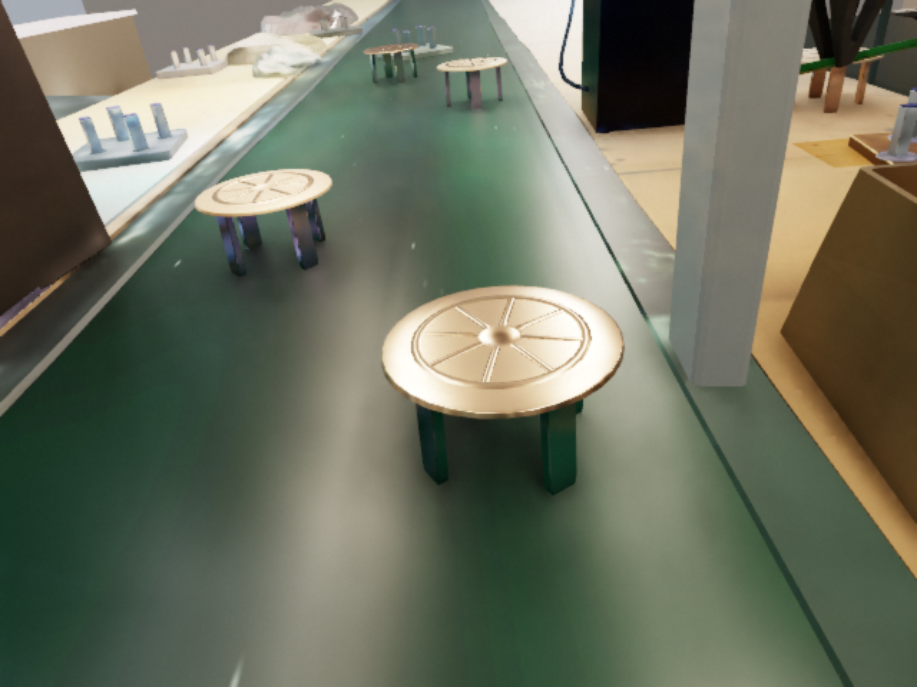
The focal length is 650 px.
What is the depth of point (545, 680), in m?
0.21
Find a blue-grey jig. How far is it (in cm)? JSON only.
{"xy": [93, 158], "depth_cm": 82.8}
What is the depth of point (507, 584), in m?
0.25
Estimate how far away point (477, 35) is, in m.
1.80
